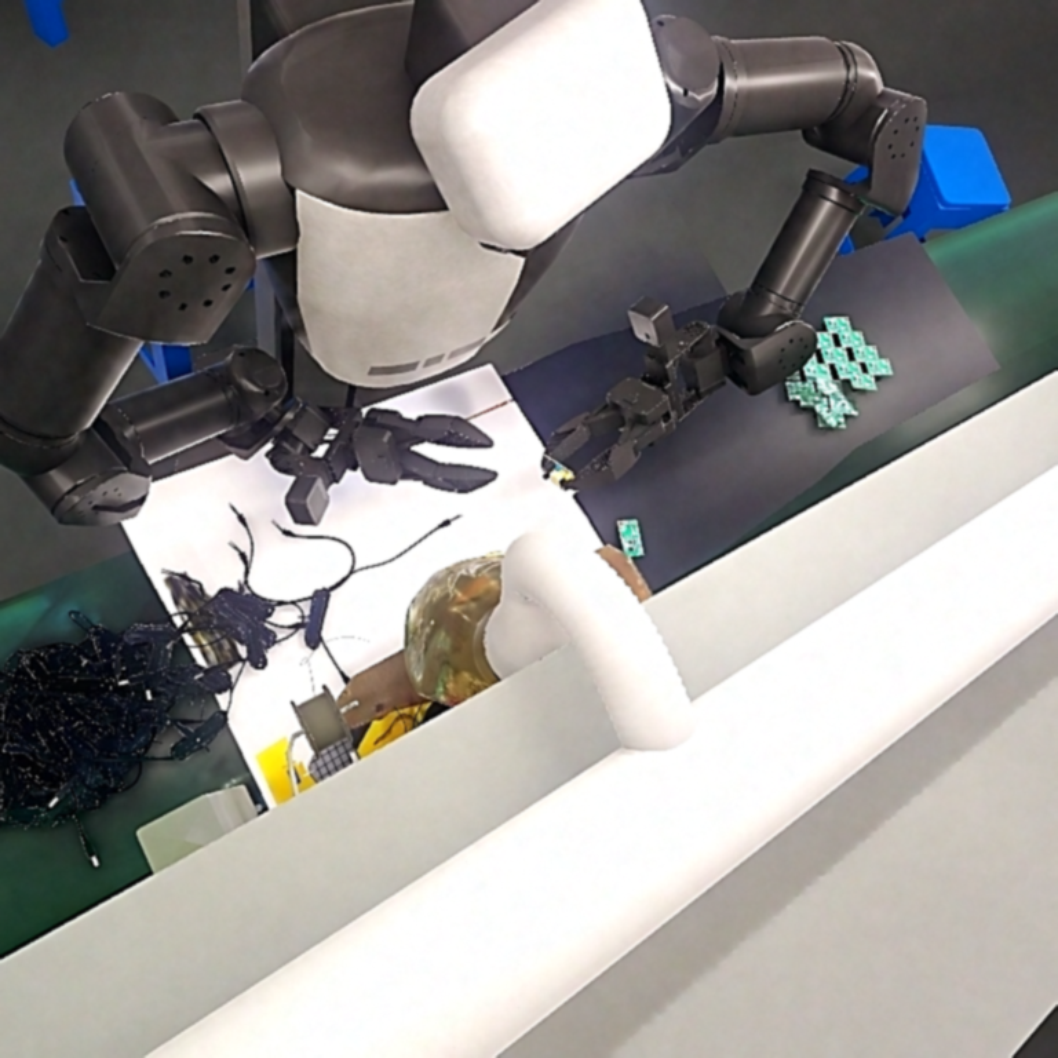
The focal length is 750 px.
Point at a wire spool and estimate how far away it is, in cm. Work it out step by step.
Position in the image: (320, 726)
Edge pixels: (304, 730), (341, 712)
Size in pixels = √((341 - 304)² + (730 - 712)²) = 41 px
Physical size ≈ 3.1 cm
Depth = focal length × physical size / size in pixels = 750 × 3.1 / 41 = 56.7 cm
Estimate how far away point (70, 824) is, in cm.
86.5
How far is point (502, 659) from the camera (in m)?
0.648
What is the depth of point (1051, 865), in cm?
69.4
